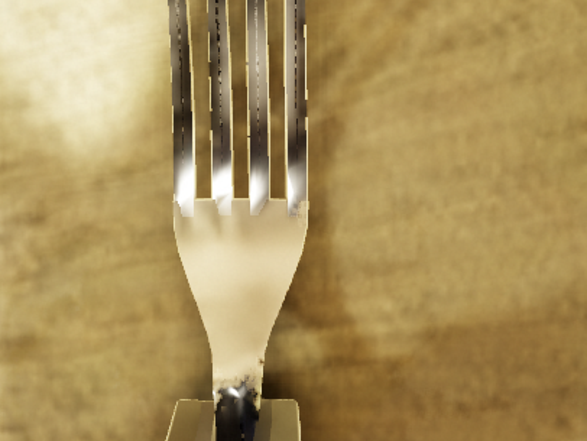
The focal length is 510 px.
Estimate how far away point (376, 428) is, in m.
0.095
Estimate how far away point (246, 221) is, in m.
0.090
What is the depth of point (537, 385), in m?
0.094
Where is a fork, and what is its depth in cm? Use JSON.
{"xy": [249, 245], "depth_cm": 9.0}
